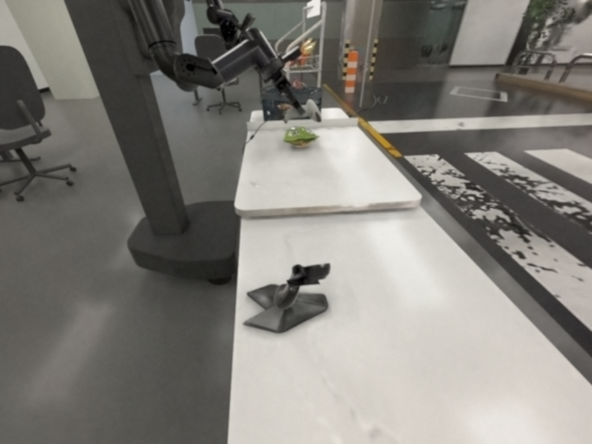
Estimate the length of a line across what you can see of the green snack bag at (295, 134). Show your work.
True span ≈ 12.7 cm
Edges: (286, 131), (313, 141)
Span in the image = √((313 − 286)² + (141 − 131)²) = 29 px
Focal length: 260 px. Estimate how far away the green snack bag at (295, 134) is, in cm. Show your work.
Depth = focal length × true span ÷ span in the image = 260 × 12.7 ÷ 29 = 113.9 cm
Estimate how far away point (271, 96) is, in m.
1.431
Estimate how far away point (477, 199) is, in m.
2.226
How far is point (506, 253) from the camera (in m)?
1.699
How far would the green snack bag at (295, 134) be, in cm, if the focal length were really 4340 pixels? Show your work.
Depth = focal length × true span ÷ span in the image = 4340 × 12.7 ÷ 29 = 1900.6 cm
